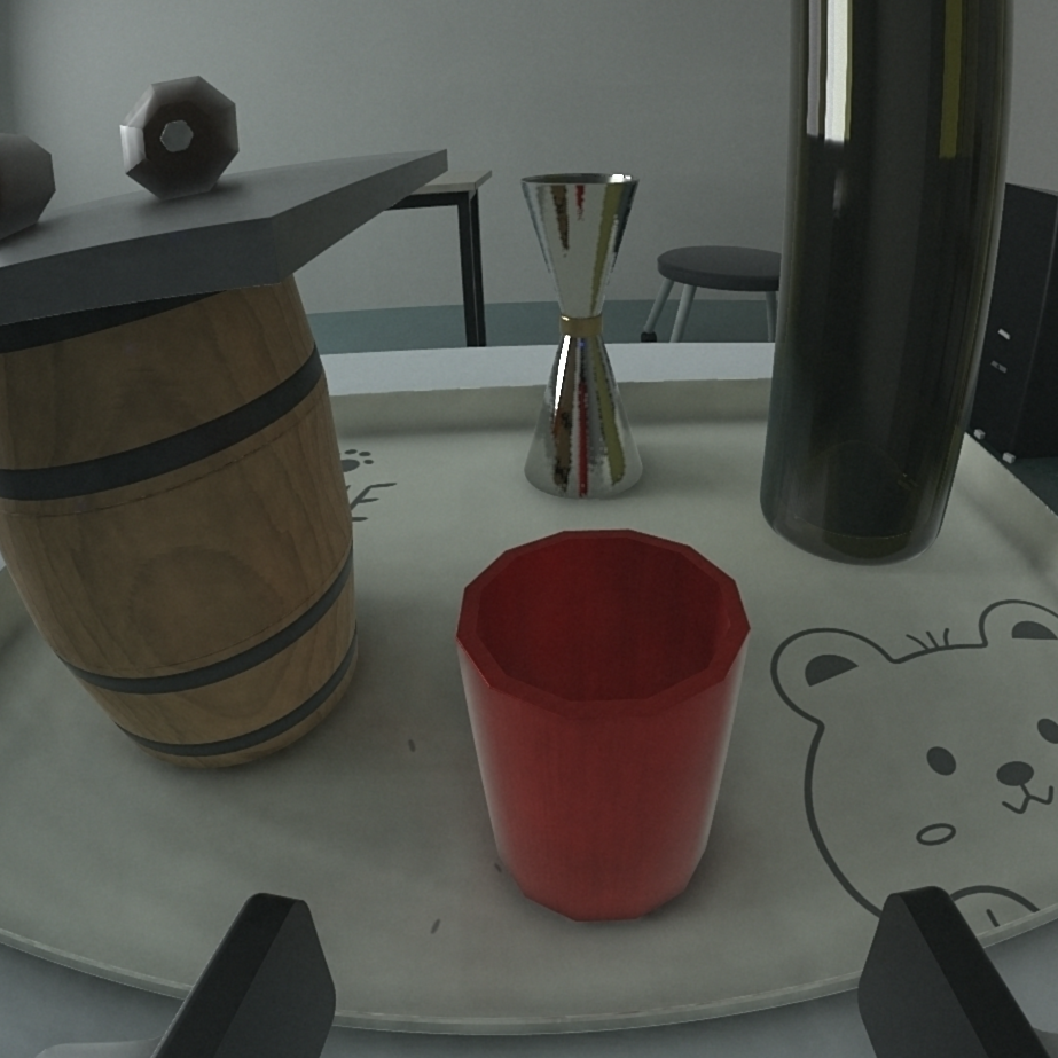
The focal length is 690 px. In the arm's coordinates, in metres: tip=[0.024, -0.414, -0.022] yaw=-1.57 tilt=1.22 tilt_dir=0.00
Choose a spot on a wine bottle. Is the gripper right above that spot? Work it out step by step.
Wine bottle: pixel (899, 219)
Spot straight below the gripper: (597, 1016)
Offset right in the picture ≈ 0.083 m
Offset up in the picture ≈ 0.141 m
Picture right, in the arm's axes = (cos(yaw), sin(yaw)) = (cos(-1.57), sin(-1.57)) = (0.001, -1.000)
Picture up, in the arm's axes = (-sin(yaw), cos(yaw)) = (1.000, 0.001)
Move = offset right × picture right + offset up × picture up = 0.083 × (0.001, -1.000) + 0.141 × (1.000, 0.001) = (0.141, -0.083) m
Target = tip + move = (0.024, -0.414) + (0.141, -0.083) = (0.165, -0.497) m
Distance to move = √(0.141² + (-0.083)²) = 0.164 m
Lined up (within 0.02 m)? 0.164 ≥ 0.02, so no
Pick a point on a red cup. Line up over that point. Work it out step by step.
Red cup: pixel (571, 739)
Spot straight below the gripper: (597, 1016)
Offset right in the picture ≈ -0.003 m
Offset up in the picture ≈ 0.024 m
Picture right, in the arm's axes = (cos(yaw), sin(yaw)) = (cos(-1.57), sin(-1.57)) = (0.001, -1.000)
Picture up, in the arm's axes = (-sin(yaw), cos(yaw)) = (1.000, 0.001)
Move = offset right × picture right + offset up × picture up = -0.003 × (0.001, -1.000) + 0.024 × (1.000, 0.001) = (0.024, 0.003) m
Target = tip + move = (0.024, -0.414) + (0.024, 0.003) = (0.048, -0.411) m
Distance to move = √(0.024² + 0.003²) = 0.024 m
Lined up before moving (within 0.02 m)? 0.024 ≥ 0.02, so no
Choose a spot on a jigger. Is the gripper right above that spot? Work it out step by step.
Jigger: pixel (578, 391)
Spot straight below the gripper: (597, 1016)
Offset right in the picture ≈ -0.005 m
Offset up in the picture ≈ 0.199 m
Picture right, in the arm's axes = (cos(yaw), sin(yaw)) = (cos(-1.57), sin(-1.57)) = (0.001, -1.000)
Picture up, in the arm's axes = (-sin(yaw), cos(yaw)) = (1.000, 0.001)
Move = offset right × picture right + offset up × picture up = -0.005 × (0.001, -1.000) + 0.199 × (1.000, 0.001) = (0.199, 0.005) m
Target = tip + move = (0.024, -0.414) + (0.199, 0.005) = (0.223, -0.409) m
Distance to move = √(0.199² + 0.005²) = 0.199 m
Lined up (within 0.02 m)? 0.199 ≥ 0.02, so no
